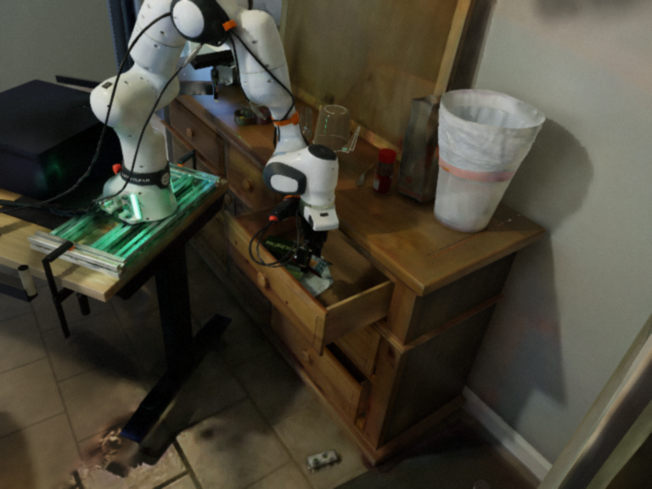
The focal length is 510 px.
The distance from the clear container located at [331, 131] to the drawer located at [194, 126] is 0.73m.
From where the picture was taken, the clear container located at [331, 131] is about 1.69m away.
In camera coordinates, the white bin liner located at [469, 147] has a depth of 1.24m.
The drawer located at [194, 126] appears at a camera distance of 2.15m.
